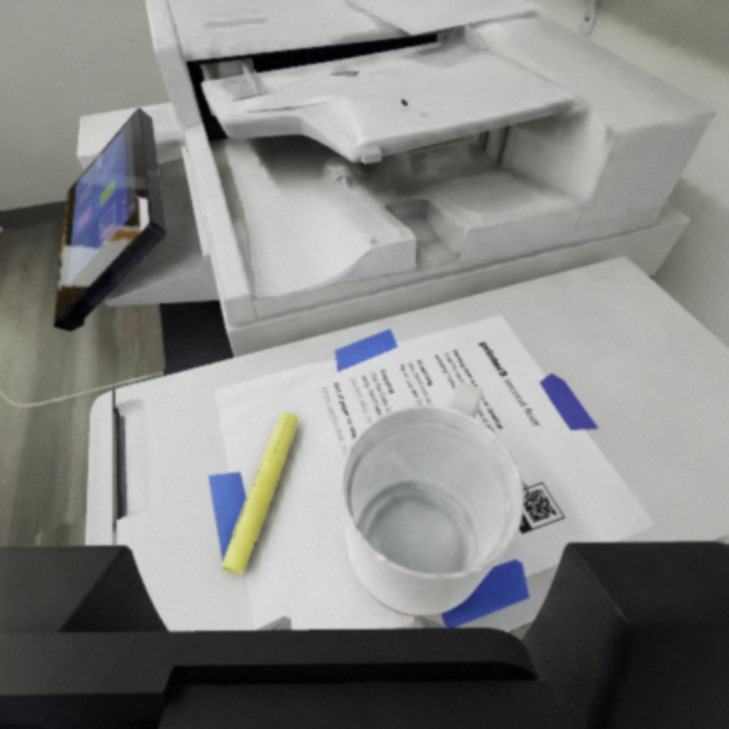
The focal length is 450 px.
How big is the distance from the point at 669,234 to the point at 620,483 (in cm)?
35.1

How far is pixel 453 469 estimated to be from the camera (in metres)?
0.278

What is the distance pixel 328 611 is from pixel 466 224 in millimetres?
346

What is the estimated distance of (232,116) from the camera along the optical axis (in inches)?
18.35

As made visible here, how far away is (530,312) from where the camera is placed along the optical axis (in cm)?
44.7

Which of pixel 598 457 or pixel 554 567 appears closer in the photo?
pixel 554 567

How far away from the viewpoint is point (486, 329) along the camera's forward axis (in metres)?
0.432

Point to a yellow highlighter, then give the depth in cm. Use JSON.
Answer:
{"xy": [248, 531], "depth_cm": 29.9}

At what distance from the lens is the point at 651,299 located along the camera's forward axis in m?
0.457

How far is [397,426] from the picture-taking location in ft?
0.826

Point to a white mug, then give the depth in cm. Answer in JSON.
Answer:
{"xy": [395, 491], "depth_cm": 30.6}

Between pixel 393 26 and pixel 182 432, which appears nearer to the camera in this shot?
pixel 182 432

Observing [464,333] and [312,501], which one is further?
[464,333]

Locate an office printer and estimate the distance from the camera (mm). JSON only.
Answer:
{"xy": [480, 160], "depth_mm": 573}

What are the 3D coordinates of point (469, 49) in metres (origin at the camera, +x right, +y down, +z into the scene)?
(0.126, -0.380, 0.543)

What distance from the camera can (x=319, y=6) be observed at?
23.21 inches

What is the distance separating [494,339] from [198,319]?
0.441m

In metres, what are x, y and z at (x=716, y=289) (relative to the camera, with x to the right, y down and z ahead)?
(0.475, -0.101, 0.607)

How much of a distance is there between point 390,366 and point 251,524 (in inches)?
7.00

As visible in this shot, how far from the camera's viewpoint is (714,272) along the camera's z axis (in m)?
0.605
